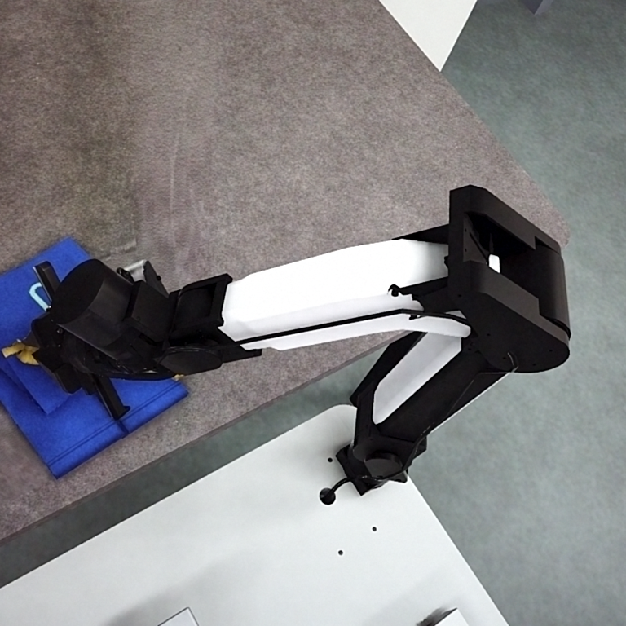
What's the distance from my viewpoint to the spot at pixel [372, 103]? A rough figure will do.

It's about 115 cm away.

Depth of the spot at pixel [173, 206] from the viewer? A rough figure will do.

I'd estimate 95 cm.

the spot at pixel [519, 376] further from lens than the spot at pixel [309, 354]

Yep

depth of the spot at pixel [66, 94]
A rough figure will do.

About 100 cm.

How far apart, point to point, are the spot at pixel [424, 209] and the spot at pixel [417, 495]? A rough figure will do.

Best guess: 43 cm.

Is the spot at pixel [424, 209] nearer to the camera than the spot at pixel [417, 495], or the other way round?

The spot at pixel [417, 495] is closer to the camera.

Distance of the spot at pixel [309, 354] relative to the spot at pixel [173, 206]? A rough figure will do.

Approximately 27 cm.

